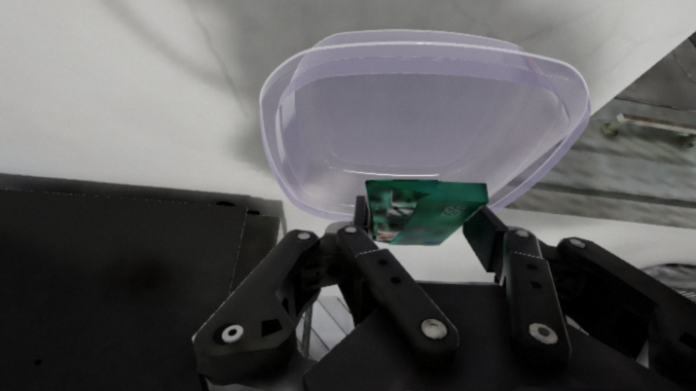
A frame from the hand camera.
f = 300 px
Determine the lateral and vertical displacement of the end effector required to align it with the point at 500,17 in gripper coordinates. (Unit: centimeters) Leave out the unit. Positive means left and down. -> [-3.8, -9.7]
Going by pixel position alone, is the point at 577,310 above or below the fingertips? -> below
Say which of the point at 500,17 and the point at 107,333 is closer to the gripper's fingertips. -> point at 500,17
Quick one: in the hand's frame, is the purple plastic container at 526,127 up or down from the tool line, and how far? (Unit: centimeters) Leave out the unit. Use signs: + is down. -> -3.9
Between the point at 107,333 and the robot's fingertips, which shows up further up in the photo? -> the robot's fingertips
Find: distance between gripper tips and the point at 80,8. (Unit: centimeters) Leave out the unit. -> 19.8
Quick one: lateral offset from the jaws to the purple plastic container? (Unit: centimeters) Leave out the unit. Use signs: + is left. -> -7.2
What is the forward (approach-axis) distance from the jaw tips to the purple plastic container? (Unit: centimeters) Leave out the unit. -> 3.7
